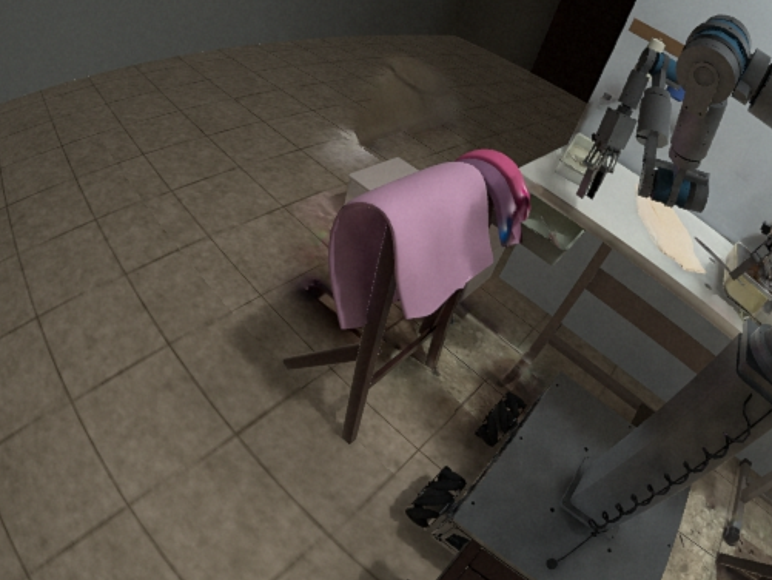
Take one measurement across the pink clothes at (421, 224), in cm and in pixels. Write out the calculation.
True size ≈ 23.5 cm
Edge pixels: (403, 176), (448, 296)
Size in the image = √((448 − 403)² + (296 − 176)²) = 128 px
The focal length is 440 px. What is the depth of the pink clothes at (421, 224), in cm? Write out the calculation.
Depth = focal length × true size / size in the image = 440 × 23.5 / 128 = 80.8 cm
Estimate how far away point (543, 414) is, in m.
1.13
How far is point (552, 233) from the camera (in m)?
1.11
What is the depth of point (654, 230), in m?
1.15
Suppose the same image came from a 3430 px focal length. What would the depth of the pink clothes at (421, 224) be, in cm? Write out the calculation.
Depth = focal length × true size / size in the image = 3430 × 23.5 / 128 = 629.7 cm
